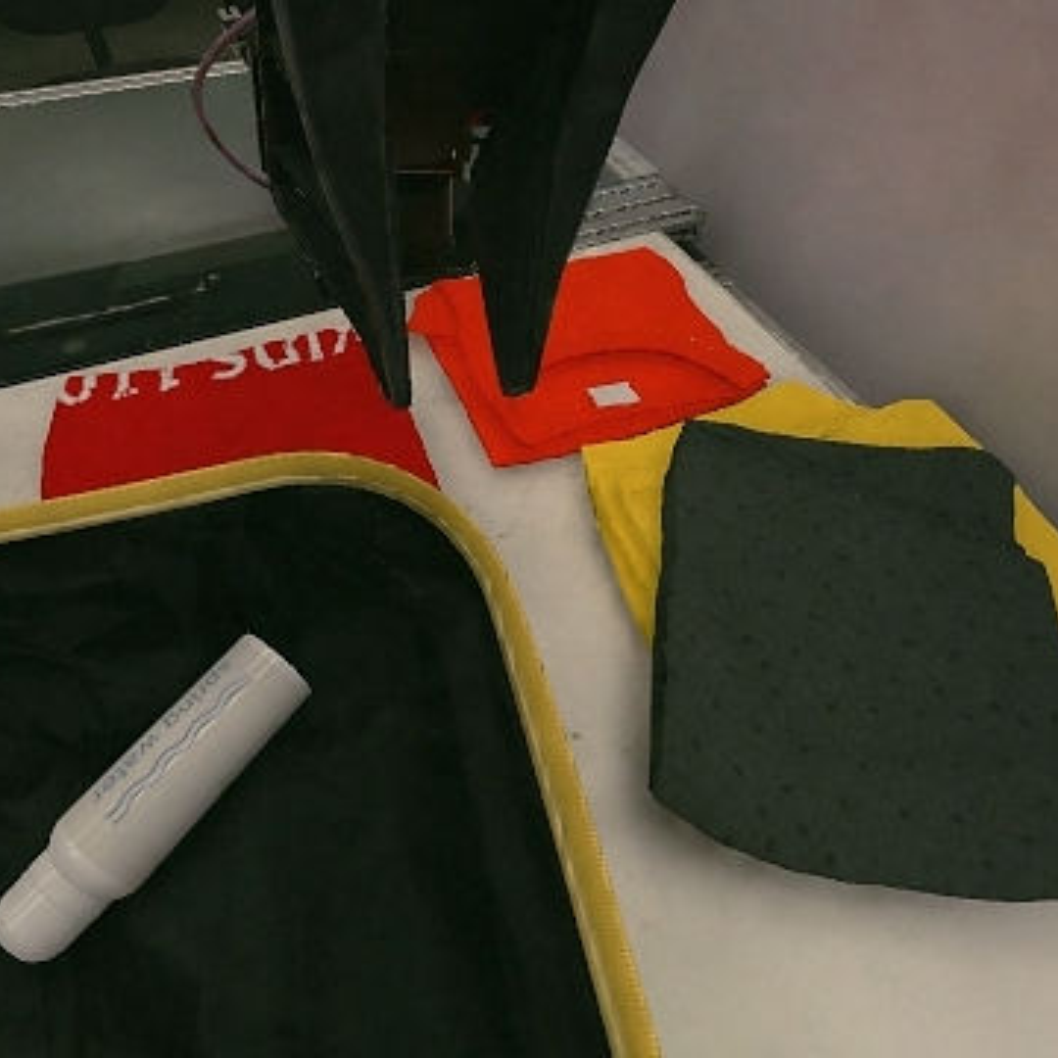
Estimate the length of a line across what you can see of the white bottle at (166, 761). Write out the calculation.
Actual size ≈ 4.2 cm
Opposite edges: (142, 737), (211, 806)
Apparent size = √((211 − 142)² + (806 − 737)²) = 98 px
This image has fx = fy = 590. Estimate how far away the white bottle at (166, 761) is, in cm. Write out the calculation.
Distance from the camera = focal length × actual size ÷ apparent size = 590 × 4.2 ÷ 98 = 25.3 cm
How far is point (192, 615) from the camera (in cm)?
28.6
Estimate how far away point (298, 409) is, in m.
0.431
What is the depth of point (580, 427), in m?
0.423
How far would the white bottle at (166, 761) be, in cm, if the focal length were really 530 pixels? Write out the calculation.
Distance from the camera = focal length × actual size ÷ apparent size = 530 × 4.2 ÷ 98 = 22.7 cm
